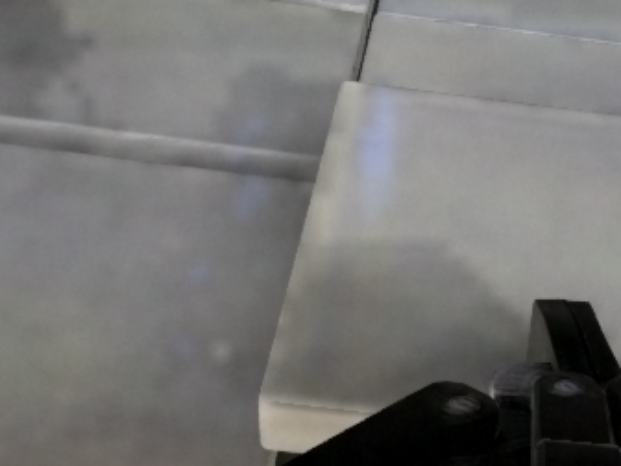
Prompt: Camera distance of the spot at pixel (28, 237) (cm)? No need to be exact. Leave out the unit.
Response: 27

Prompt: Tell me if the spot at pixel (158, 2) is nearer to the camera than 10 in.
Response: No.

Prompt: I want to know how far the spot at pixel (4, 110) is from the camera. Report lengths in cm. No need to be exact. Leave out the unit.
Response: 32

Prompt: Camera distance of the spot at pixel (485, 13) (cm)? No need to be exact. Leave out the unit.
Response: 42

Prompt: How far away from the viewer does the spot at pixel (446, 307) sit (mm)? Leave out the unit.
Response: 186

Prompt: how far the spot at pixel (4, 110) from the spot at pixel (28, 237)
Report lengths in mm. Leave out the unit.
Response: 71

